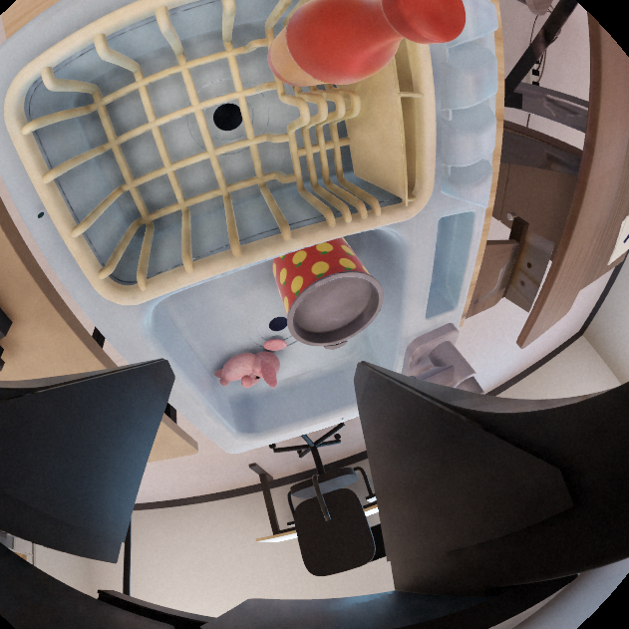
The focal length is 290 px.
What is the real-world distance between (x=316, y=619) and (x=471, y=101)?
0.18 metres

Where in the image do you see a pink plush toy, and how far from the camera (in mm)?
(256, 363), 261 mm

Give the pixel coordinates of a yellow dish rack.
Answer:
(376, 136)

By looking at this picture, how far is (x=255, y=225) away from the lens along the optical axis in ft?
0.48

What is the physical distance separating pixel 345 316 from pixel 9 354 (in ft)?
1.40

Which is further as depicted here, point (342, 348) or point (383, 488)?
point (342, 348)

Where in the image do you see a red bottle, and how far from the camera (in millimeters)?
[311, 52], 60 millimeters

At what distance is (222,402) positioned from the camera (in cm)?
27.3

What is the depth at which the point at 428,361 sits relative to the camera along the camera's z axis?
0.26m

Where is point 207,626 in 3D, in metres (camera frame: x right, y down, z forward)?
(-0.013, 0.042, 0.020)

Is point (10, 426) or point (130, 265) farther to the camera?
point (130, 265)

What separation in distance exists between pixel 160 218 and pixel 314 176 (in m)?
0.10

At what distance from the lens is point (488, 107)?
4.15 inches

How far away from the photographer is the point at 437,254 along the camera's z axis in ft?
0.77

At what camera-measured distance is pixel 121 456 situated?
65 millimetres

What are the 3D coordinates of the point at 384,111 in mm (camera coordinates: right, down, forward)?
(35, -97, 113)

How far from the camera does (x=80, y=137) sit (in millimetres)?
101

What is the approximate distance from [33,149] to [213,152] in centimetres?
9.8

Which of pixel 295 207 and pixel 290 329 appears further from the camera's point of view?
pixel 290 329

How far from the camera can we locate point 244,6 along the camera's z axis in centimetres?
7.3
